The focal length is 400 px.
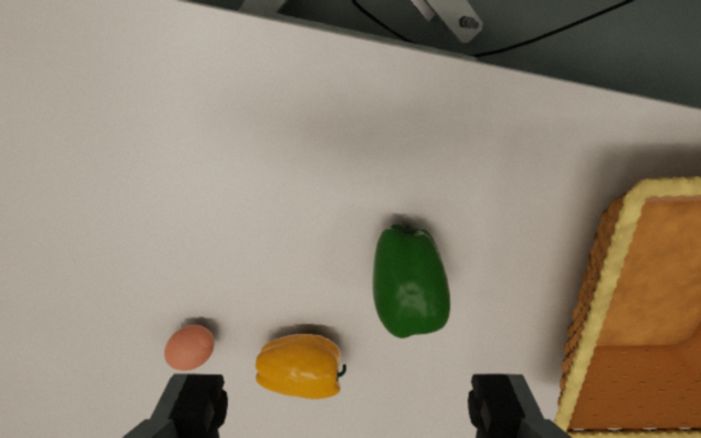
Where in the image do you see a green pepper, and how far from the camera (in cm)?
(403,296), 38.4 cm

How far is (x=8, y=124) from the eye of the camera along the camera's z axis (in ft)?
1.300

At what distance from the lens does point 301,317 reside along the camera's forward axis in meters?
0.507

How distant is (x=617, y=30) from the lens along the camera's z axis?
1029mm

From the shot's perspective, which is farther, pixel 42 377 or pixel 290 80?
pixel 42 377

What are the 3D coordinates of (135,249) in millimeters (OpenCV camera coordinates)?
(-247, 35, 462)

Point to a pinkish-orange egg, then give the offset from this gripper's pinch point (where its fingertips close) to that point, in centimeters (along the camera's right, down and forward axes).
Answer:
(185, 346), offset (-19.1, 9.5, 34.0)

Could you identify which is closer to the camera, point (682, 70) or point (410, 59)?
point (410, 59)

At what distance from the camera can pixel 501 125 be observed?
39.2 centimetres

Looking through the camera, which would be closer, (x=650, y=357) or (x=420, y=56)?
(x=420, y=56)

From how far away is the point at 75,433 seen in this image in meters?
0.618

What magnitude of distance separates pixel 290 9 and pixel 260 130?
760mm

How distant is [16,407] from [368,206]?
607 millimetres

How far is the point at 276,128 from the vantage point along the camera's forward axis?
0.396 m

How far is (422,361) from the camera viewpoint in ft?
1.776

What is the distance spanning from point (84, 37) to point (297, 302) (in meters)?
0.344

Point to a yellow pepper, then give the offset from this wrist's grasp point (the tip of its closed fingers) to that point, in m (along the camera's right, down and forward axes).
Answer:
[289,366], offset (-0.068, 0.114, 0.329)

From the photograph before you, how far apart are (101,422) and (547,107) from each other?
730 mm

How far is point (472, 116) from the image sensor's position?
38.9 cm

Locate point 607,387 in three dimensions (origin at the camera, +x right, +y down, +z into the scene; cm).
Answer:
(31.6, 20.7, 49.6)
